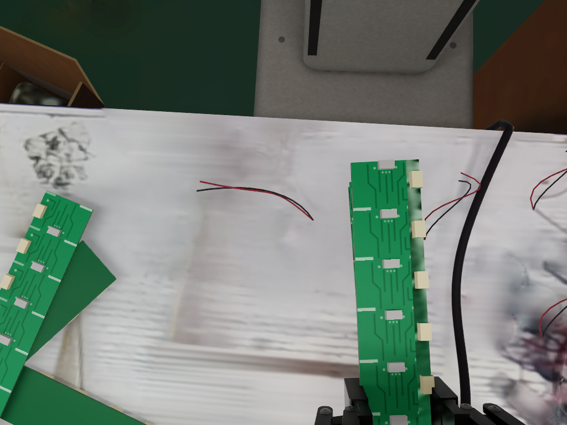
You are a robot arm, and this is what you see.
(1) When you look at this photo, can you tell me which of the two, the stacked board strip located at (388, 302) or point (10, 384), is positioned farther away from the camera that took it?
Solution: point (10, 384)
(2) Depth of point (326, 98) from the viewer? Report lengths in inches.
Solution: 28 in
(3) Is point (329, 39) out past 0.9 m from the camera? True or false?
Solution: false
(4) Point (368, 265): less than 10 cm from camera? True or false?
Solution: false
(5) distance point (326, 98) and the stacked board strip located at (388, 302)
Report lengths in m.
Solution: 0.58 m
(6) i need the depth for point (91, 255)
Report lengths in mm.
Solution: 227 mm
